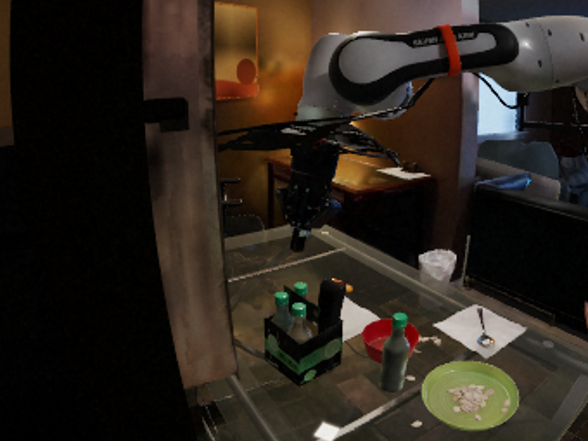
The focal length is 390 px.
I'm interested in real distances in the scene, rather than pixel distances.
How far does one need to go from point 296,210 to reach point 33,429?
18.88 inches

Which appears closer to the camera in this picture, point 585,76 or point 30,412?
point 30,412

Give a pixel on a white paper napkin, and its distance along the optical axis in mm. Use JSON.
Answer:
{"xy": [471, 325], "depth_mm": 829}

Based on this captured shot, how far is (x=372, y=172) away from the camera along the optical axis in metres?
2.488

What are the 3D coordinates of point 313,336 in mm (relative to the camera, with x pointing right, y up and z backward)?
(37, -218, -702)

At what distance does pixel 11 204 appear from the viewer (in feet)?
0.829

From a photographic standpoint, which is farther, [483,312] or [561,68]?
[483,312]

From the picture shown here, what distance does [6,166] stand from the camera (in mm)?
243

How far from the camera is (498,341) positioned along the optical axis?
75.7cm

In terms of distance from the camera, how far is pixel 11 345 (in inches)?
10.80

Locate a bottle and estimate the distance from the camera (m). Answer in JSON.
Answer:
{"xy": [389, 360], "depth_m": 0.638}

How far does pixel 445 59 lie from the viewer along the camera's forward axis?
0.421 metres

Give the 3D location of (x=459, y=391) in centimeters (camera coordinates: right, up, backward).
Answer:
(30.6, -32.9, -63.4)

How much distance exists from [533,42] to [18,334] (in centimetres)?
67.9

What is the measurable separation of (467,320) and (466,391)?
0.258m

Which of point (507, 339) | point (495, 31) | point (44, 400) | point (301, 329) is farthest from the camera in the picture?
point (507, 339)

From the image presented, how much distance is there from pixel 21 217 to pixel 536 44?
0.616 metres

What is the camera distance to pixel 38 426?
280 millimetres

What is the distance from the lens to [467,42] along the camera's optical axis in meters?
0.413

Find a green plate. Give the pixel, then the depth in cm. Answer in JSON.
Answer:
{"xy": [488, 374], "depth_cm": 66.2}
